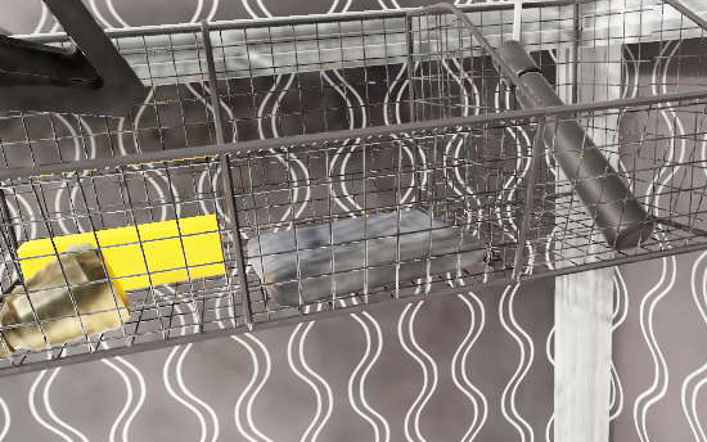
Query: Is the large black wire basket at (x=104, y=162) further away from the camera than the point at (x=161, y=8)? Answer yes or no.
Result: no
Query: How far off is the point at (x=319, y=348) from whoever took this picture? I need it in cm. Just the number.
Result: 40.8
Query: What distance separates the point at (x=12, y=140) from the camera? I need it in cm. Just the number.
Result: 33.0
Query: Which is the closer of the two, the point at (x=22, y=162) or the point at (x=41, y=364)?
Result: point at (x=41, y=364)
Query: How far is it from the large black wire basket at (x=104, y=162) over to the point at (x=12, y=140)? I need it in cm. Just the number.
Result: 19.5
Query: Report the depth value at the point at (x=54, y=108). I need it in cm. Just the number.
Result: 20.3
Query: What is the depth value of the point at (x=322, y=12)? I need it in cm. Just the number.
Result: 35.6
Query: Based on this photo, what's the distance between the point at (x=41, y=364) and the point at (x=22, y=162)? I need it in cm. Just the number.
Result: 17.0
